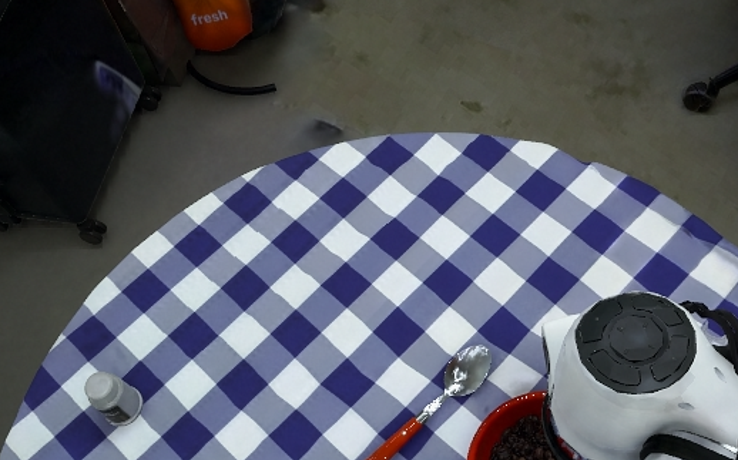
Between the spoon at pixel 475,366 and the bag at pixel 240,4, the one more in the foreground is the spoon.
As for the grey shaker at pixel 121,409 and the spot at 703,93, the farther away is the spot at 703,93.
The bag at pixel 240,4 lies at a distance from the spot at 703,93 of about 1.0 m.
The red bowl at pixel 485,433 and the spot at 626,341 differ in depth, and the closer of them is the spot at 626,341.
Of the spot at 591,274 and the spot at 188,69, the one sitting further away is the spot at 188,69.
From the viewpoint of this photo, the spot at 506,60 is 2.1 m away.
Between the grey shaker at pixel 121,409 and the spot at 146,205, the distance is 1.1 m.
